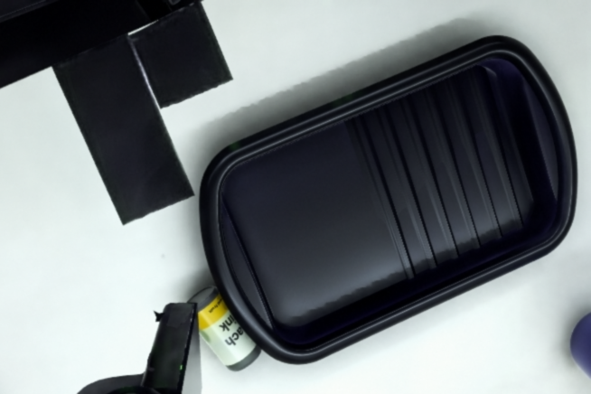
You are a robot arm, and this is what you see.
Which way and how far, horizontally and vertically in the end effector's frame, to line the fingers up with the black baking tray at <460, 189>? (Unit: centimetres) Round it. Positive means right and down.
11, 7
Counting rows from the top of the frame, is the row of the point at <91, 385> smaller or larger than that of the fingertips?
larger
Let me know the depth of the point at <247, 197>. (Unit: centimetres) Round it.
49
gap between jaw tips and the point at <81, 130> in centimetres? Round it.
33
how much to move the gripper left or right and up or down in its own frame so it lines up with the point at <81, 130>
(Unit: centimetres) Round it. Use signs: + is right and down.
-14, 2
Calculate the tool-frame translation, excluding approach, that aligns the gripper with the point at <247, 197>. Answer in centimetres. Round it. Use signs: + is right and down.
-3, 6
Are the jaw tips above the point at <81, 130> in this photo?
no
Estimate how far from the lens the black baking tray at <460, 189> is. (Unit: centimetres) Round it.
52
